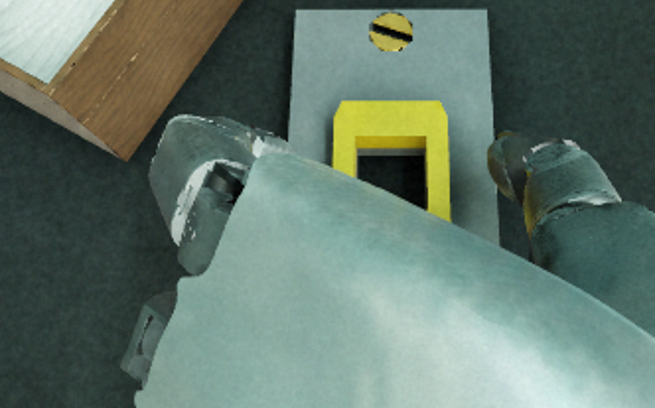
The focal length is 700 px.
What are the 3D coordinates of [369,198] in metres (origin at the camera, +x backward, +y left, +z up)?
(-0.102, -0.006, 0.001)

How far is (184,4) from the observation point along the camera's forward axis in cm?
25.2

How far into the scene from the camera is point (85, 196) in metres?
0.274

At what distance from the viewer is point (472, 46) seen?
0.255m

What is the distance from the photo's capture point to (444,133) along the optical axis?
23.3 centimetres

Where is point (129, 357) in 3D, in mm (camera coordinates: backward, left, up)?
(-119, 31, -24)

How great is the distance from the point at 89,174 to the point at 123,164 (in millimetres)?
13

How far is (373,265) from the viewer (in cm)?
8.4

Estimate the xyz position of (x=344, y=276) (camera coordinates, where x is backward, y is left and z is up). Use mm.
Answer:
(-85, -2, -9)

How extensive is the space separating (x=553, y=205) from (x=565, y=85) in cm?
13.1

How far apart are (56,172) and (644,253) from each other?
0.736 feet

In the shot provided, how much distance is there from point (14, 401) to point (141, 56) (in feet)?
0.410

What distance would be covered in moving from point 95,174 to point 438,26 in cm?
14.2

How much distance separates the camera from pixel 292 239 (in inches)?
3.64

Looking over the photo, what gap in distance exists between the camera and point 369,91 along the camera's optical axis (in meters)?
0.254

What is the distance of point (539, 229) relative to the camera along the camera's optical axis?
14.2 centimetres

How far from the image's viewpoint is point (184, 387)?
10.1 cm
